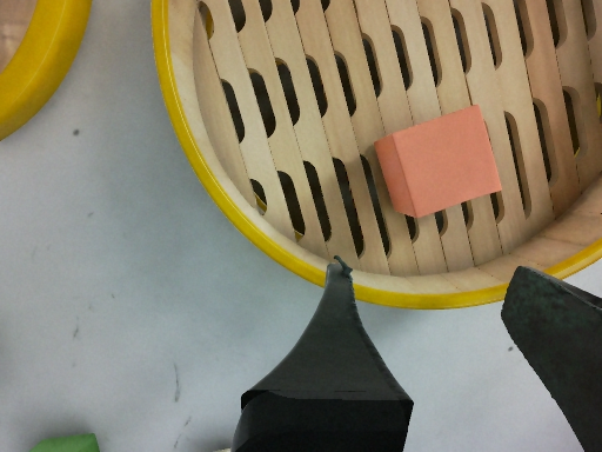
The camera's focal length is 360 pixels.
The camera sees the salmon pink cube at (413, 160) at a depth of 138 mm.
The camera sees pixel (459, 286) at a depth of 158 mm.
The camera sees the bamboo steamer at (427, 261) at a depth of 179 mm.
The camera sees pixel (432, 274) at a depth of 179 mm.
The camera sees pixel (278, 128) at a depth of 172 mm.
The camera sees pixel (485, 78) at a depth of 166 mm.
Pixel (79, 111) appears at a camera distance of 200 mm.
